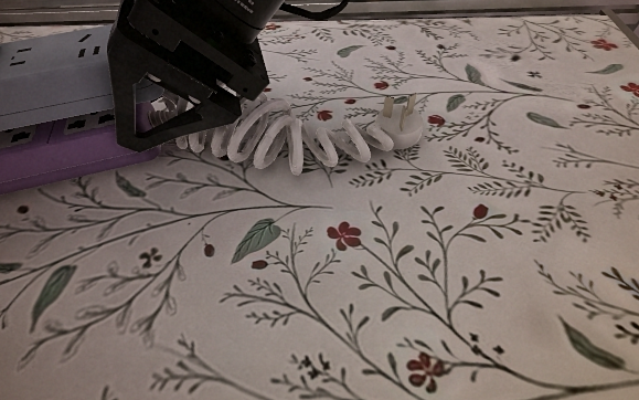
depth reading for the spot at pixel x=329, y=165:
18.9 centimetres
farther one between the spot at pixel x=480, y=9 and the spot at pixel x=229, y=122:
The spot at pixel x=480, y=9
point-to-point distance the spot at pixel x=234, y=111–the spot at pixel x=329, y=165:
6.3 centimetres
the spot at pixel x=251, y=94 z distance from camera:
16.5 centimetres
